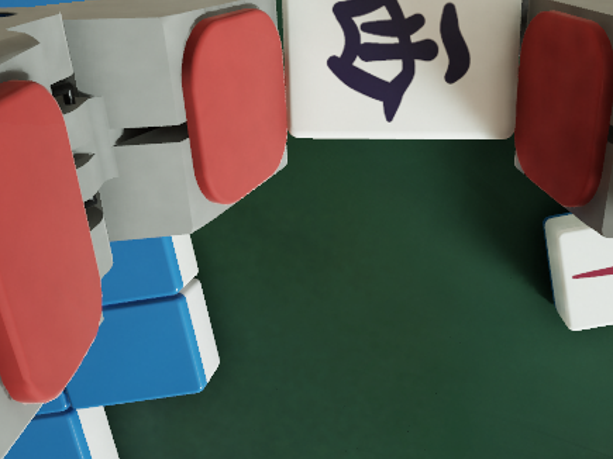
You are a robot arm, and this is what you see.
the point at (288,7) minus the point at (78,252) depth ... 5.0 centimetres.
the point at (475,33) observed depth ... 12.6 centimetres.
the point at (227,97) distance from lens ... 11.4 centimetres.
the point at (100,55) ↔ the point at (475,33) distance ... 6.7 centimetres.
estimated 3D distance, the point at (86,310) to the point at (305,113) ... 6.6 centimetres.
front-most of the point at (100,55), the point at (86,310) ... The point at (86,310).
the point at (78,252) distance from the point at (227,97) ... 4.4 centimetres.
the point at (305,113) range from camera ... 13.4 centimetres.
